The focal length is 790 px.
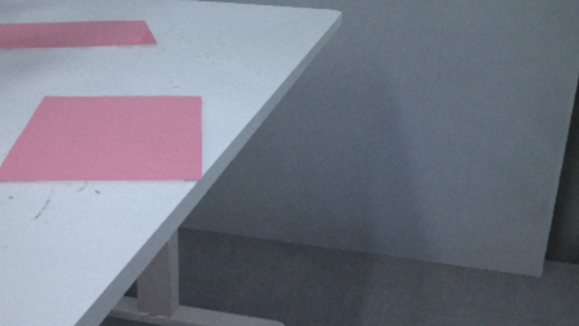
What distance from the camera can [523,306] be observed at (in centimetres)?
213.9

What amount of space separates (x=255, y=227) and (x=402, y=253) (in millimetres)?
449

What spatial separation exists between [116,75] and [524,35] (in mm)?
1266

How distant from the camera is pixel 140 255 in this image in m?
0.659

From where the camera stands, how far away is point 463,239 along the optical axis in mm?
2300

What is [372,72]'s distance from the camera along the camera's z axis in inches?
86.16

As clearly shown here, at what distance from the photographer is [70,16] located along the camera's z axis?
1.567m

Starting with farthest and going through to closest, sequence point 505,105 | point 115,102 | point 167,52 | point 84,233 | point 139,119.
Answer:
point 505,105 > point 167,52 > point 115,102 > point 139,119 > point 84,233

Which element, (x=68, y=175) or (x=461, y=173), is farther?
(x=461, y=173)

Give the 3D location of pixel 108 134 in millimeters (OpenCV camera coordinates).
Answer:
(-210, -33, 911)

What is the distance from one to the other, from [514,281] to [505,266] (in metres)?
0.057

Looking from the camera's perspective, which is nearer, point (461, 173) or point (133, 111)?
point (133, 111)

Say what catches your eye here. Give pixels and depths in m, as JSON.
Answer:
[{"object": "pink paper sheet", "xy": [128, 36], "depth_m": 1.400}]

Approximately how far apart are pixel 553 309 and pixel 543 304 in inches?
1.24

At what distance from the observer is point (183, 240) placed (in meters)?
2.405

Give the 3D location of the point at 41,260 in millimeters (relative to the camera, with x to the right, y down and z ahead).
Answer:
(-200, 79, 628)

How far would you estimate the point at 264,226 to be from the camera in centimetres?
242.1

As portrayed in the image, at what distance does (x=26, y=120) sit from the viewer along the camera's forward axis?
955 millimetres
